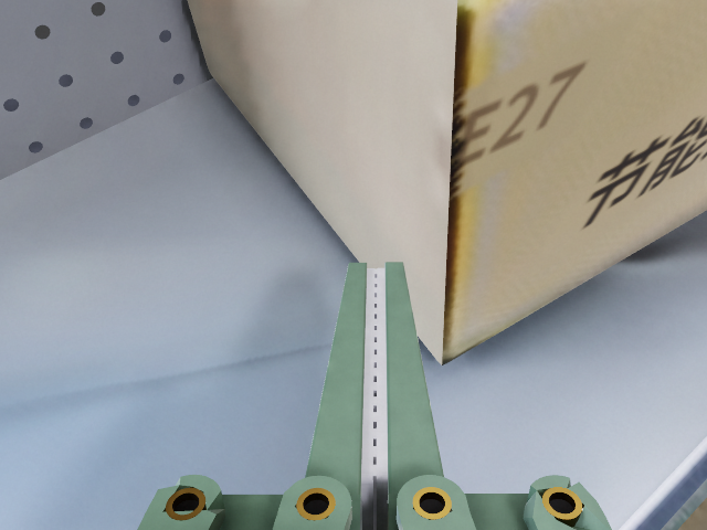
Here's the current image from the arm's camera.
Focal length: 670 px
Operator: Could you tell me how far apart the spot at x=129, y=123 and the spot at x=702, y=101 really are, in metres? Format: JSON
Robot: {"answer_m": 0.242}
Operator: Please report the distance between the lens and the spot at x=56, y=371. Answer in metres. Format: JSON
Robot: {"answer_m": 0.243}
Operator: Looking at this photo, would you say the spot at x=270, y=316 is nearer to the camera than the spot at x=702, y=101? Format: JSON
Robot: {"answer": false}
